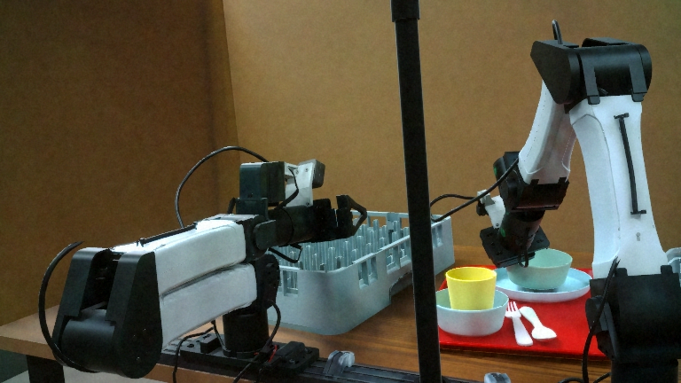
Quick one: point (674, 82) or the white fork near (521, 340), which is farther out from the camera? Use a full sentence. -> Measured from the camera, the farther of the white fork near (521, 340) and point (674, 82) is point (674, 82).
Tell me the distance between the camera and the white spoon near (541, 333). Tell me briefly. -> The white spoon near (541, 333) sits 907 millimeters from the camera.
distance camera point (105, 126)
Tell me briefly. -> The camera is separated from point (105, 126) by 1338 millimeters.
depth of point (12, 245) relative to point (456, 317), how much more
Use a full sentence. -> The offset in depth of point (12, 245) relative to point (456, 317) is 230 millimeters.
